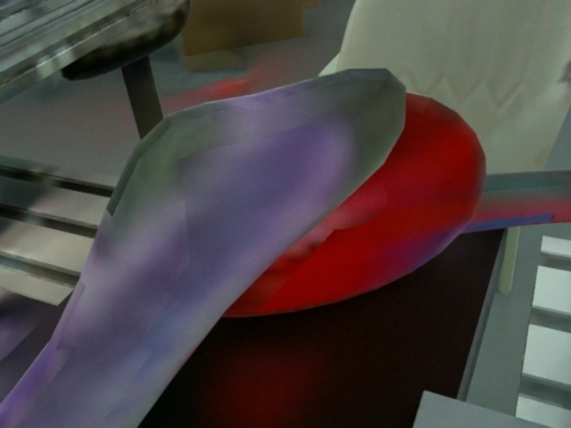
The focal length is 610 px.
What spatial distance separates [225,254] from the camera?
0.486ft

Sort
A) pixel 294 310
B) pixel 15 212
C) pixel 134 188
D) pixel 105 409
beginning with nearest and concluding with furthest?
1. pixel 134 188
2. pixel 105 409
3. pixel 294 310
4. pixel 15 212

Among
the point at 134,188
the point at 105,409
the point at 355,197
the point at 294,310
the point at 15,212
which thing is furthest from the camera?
the point at 15,212

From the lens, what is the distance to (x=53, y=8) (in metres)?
0.584

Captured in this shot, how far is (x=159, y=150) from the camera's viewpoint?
13.9cm

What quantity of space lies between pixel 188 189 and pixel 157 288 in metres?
0.026

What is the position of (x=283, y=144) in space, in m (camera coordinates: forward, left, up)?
(0.145, 0.001, 0.016)

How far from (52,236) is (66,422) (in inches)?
5.51

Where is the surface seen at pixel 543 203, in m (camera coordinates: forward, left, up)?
(0.236, -0.100, 0.004)

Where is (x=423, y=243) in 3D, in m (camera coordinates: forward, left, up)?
(0.210, -0.048, -0.010)

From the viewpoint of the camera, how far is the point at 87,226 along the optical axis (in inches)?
11.37

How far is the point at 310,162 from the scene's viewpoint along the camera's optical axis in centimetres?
14.8

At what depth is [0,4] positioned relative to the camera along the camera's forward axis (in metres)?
0.531

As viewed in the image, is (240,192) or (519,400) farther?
(519,400)

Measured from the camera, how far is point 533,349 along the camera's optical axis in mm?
191

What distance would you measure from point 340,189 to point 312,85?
0.090ft

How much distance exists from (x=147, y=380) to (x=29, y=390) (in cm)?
3.1

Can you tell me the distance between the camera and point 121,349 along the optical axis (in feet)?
0.497

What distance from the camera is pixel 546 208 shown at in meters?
0.237

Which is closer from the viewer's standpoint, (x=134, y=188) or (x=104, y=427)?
(x=134, y=188)

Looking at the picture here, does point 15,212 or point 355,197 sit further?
point 15,212

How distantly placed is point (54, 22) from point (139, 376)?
1.198ft

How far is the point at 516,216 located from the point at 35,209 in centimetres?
22.4
